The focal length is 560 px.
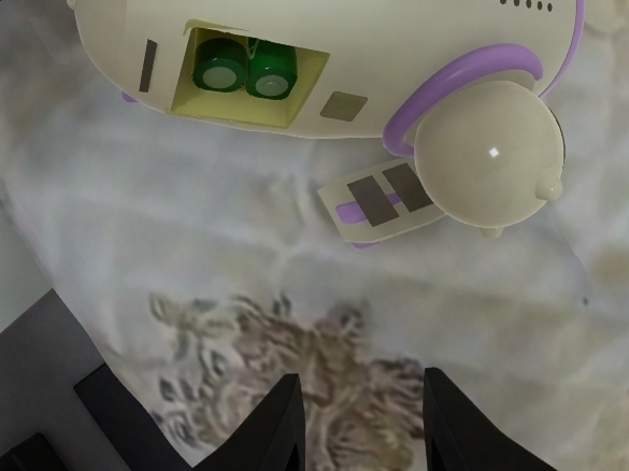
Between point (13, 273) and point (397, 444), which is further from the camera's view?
point (13, 273)

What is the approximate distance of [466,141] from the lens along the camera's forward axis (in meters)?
0.128

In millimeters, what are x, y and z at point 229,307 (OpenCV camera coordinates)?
(-33, 27, 212)

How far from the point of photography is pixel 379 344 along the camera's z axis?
209 millimetres

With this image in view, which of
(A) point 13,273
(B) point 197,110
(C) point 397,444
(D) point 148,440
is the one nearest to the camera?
(B) point 197,110

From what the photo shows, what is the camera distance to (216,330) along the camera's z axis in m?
0.212

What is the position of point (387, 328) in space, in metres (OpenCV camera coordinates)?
(0.028, 0.035, 0.209)

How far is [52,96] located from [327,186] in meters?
0.125

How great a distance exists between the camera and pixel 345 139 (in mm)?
211

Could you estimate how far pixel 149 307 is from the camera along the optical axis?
0.213 metres

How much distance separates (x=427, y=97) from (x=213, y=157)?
4.21 inches

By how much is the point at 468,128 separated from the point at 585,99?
113 millimetres

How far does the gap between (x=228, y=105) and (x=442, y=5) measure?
0.191 feet

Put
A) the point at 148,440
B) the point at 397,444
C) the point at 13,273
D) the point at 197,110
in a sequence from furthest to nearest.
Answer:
1. the point at 13,273
2. the point at 148,440
3. the point at 397,444
4. the point at 197,110

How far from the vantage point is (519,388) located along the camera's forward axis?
205mm

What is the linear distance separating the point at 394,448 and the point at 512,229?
0.324 ft

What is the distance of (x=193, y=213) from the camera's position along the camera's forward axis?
21.3cm

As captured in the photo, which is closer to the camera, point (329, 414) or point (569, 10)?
point (569, 10)

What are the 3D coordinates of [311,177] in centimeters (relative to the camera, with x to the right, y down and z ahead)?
(-0.1, -2.2, 21.1)

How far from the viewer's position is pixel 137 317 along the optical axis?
214 millimetres

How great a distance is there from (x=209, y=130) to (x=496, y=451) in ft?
0.571

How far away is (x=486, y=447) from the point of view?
71 mm
